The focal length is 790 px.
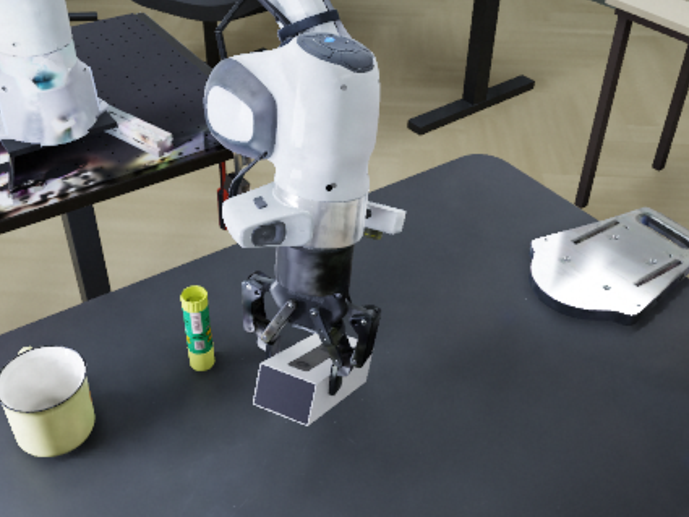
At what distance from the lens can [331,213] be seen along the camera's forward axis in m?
0.699

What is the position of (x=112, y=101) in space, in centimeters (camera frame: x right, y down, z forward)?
(-40.8, -27.7, 138.1)

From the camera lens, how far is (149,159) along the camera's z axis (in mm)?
1237

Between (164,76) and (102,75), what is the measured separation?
0.115 metres

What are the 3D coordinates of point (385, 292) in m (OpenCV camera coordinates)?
(0.056, 0.046, 1.098)

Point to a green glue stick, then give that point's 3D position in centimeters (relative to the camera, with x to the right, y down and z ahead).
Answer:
[195,310], at (-17.2, 5.9, 91.5)

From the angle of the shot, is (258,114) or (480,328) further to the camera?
(480,328)

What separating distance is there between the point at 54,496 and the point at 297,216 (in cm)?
41.5

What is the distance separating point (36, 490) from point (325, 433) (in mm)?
313

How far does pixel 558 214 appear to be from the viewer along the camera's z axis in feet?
4.088

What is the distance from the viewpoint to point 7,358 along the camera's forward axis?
3.247 feet

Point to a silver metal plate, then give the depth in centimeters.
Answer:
[647,266], 112.0 centimeters

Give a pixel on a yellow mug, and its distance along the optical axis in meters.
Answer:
(54, 410), 0.830 meters

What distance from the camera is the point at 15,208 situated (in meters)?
1.131

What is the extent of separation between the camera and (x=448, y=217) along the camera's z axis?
1.234 metres

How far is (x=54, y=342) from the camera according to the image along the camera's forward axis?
1013 millimetres

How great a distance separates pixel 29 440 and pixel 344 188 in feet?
1.475

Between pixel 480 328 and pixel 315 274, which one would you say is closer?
pixel 315 274

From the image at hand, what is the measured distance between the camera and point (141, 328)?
1.036m

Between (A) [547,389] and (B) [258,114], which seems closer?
(B) [258,114]
